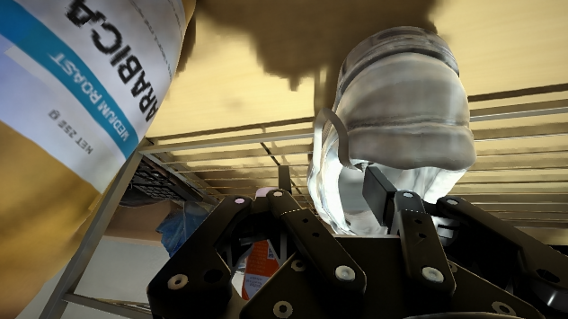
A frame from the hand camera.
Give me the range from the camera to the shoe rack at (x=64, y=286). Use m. roughly 0.292 meters
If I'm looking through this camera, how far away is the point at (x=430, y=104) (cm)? roughly 13.1 centimeters
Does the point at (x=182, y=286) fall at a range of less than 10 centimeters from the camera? yes
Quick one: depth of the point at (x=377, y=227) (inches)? roughly 9.0 inches
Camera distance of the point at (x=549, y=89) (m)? roughly 0.215 meters
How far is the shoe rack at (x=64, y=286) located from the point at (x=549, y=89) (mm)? roughly 520 millimeters
